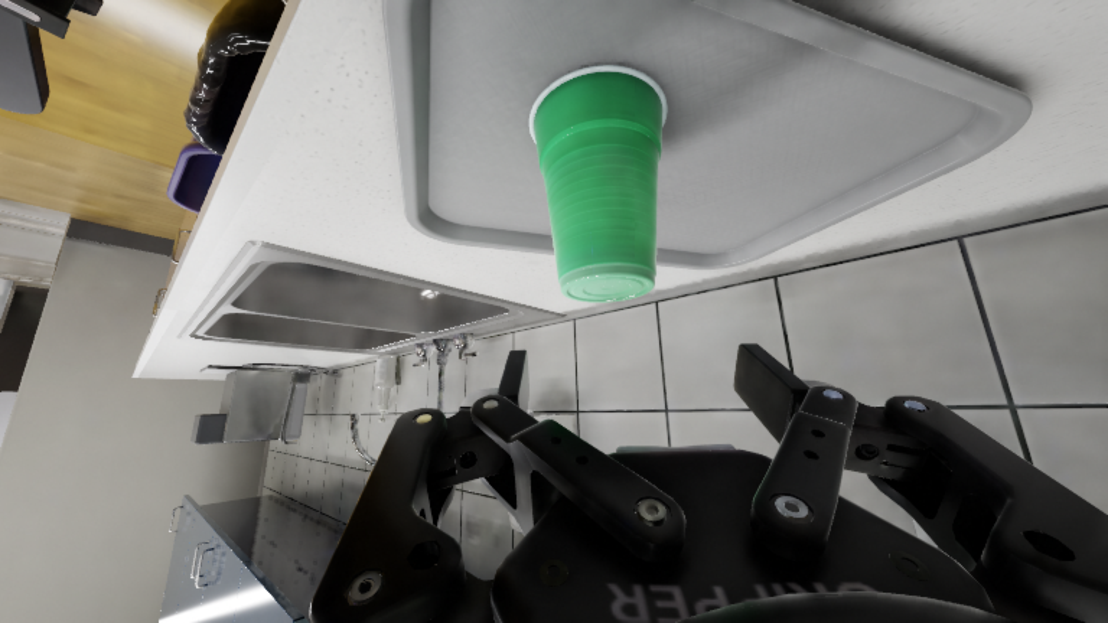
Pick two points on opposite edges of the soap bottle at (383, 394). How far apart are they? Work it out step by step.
Actual span ≈ 22.8 cm
Edges: (381, 422), (387, 354)
Span in the image = √((387 − 381)² + (422 − 354)²) = 68 px
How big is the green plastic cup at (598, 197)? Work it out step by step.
Actual span ≈ 13.8 cm
Edges: (598, 65), (598, 302)
Span in the image = 302 − 65 = 237 px
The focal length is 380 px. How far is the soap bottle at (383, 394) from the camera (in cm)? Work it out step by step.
Distance from the camera = focal length × actual span ÷ span in the image = 380 × 22.8 ÷ 68 = 127.4 cm
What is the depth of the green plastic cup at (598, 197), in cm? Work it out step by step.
Distance from the camera = focal length × actual span ÷ span in the image = 380 × 13.8 ÷ 237 = 22.1 cm
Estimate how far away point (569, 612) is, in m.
0.060
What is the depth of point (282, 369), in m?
1.678
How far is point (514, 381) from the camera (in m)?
0.130
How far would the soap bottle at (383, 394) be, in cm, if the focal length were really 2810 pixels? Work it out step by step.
Distance from the camera = focal length × actual span ÷ span in the image = 2810 × 22.8 ÷ 68 = 942.2 cm
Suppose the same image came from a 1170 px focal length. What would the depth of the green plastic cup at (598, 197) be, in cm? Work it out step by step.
Distance from the camera = focal length × actual span ÷ span in the image = 1170 × 13.8 ÷ 237 = 68.1 cm
